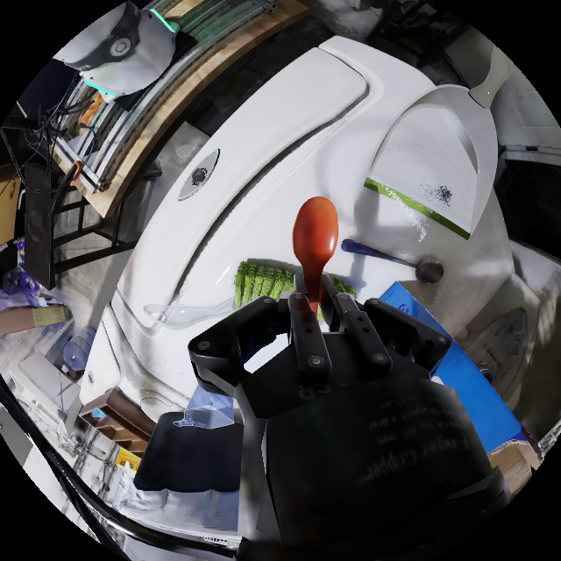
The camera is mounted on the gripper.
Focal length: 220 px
Q1. Measure the gap from the fingertips to the green brush near x=172, y=315. Measure in cm.
A1. about 22.2 cm

Q2. What's the depth of the clear plastic dustpan near x=410, y=153 in this frame in cm?
A2. about 20.7 cm

Q3. Would the gripper still be short of the white appliance panel near x=323, y=96 after advancing 20 cm in the direction it points?
A3. no

Q4. left/right + up/down from the tool axis to the white appliance panel near x=323, y=96
Measure in cm.
A4. 3.2 cm to the right, then 20.1 cm up

Q5. What left-right and up-down translation of the end effector aligns it with the clear plastic dustpan near x=410, y=153, leaving depth alone in cm?
A5. 13.9 cm to the right, then 13.3 cm up

